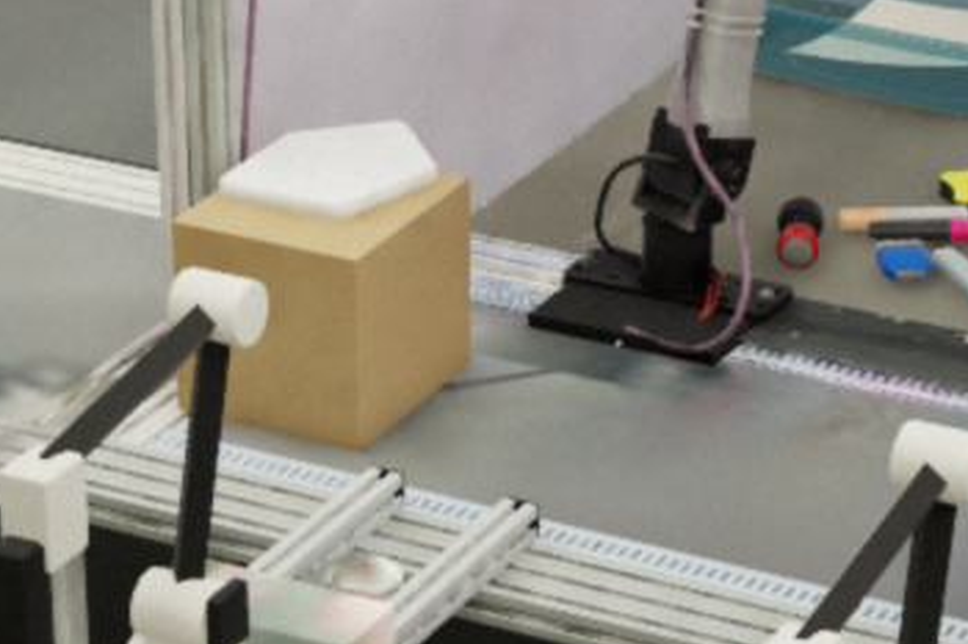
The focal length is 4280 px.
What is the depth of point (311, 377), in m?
3.500
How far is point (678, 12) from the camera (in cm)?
442.6
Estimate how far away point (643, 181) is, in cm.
376.1
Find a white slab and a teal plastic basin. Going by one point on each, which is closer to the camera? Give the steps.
White slab: at (385, 156), depth ≈ 359.8 cm
Teal plastic basin: at (814, 37), depth ≈ 420.3 cm
Compare the depths: 359.8 < 420.3
Closer: white slab
